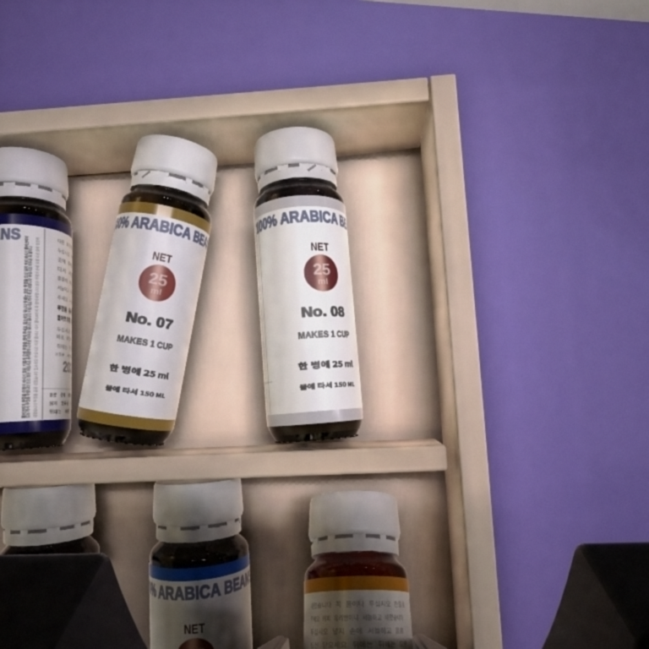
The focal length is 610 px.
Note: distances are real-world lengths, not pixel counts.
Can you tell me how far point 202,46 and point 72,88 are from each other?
1.65 inches

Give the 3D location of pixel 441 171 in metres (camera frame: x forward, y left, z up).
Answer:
(0.144, -0.028, 0.036)

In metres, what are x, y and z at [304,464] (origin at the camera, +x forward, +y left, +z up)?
(0.139, 0.005, -0.032)

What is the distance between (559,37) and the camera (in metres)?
0.175

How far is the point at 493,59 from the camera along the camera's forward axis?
0.577 ft

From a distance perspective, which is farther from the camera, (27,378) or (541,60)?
(541,60)

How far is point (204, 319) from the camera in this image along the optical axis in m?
0.170

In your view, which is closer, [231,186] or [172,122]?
[172,122]

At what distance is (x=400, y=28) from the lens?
179 millimetres

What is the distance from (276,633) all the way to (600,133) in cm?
16.2

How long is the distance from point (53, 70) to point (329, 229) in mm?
108

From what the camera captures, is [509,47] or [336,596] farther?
[509,47]

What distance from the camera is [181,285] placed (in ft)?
0.500

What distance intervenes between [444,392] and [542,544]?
0.158 feet

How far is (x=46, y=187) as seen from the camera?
161 mm

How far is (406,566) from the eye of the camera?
156 millimetres

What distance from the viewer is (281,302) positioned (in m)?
0.145

